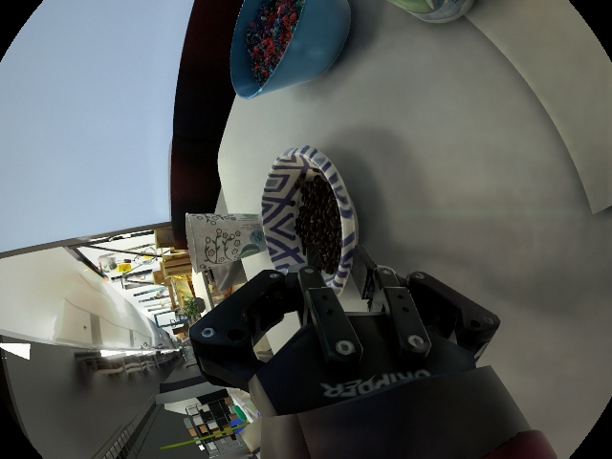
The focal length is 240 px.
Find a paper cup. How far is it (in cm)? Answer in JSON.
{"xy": [224, 247], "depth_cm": 30.3}
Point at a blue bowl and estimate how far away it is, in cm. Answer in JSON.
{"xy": [316, 21], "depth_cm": 13.0}
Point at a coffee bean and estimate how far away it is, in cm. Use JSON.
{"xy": [316, 224], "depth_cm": 24.6}
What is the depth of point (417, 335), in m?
0.07
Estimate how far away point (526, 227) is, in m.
0.09
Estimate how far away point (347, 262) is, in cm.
16.9
